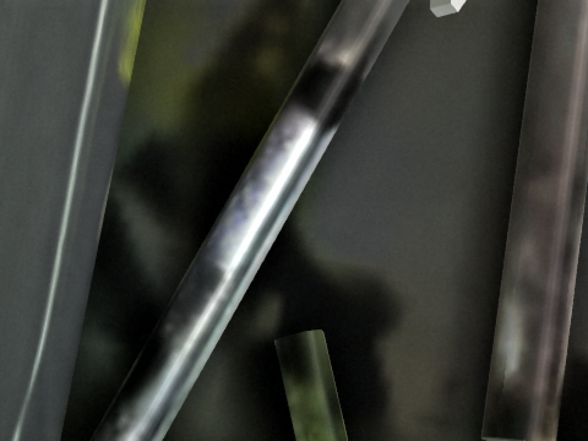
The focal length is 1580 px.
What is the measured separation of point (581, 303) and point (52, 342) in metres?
0.104

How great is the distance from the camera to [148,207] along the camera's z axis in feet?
1.027

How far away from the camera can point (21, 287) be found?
0.240 metres

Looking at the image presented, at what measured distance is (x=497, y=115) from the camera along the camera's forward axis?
31.7 centimetres

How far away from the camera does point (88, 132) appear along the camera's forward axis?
0.914 feet

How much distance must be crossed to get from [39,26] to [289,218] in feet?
0.329

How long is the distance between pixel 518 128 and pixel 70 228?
3.77 inches

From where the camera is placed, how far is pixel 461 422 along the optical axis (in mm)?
305

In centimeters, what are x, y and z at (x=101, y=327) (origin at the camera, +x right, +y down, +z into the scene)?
(-3.7, 2.1, 30.8)

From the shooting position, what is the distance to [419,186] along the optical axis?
12.37 inches

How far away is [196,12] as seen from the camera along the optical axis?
0.321m

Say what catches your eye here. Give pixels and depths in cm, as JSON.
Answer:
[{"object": "short metal bar", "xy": [559, 112], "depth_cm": 30.3}, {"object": "thin rod", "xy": [319, 408], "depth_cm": 29.5}]

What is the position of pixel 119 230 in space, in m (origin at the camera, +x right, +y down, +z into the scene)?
(-0.034, 0.002, 0.312)

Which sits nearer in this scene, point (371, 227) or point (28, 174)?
point (28, 174)

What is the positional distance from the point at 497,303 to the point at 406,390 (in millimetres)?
25

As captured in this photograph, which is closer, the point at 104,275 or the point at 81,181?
the point at 81,181

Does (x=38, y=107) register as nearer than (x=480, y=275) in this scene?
Yes

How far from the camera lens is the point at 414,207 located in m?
0.313
